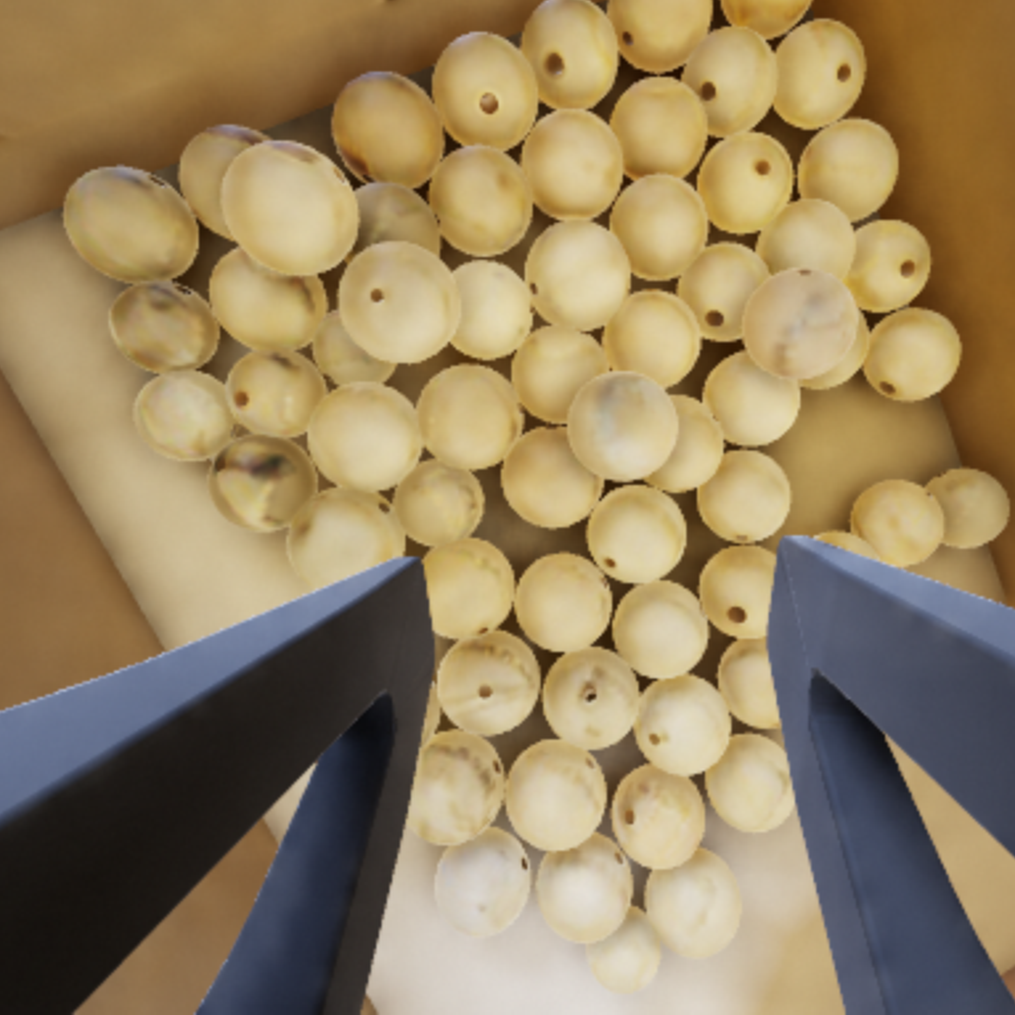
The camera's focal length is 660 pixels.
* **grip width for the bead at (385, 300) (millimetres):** 28
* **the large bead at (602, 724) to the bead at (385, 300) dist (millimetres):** 125
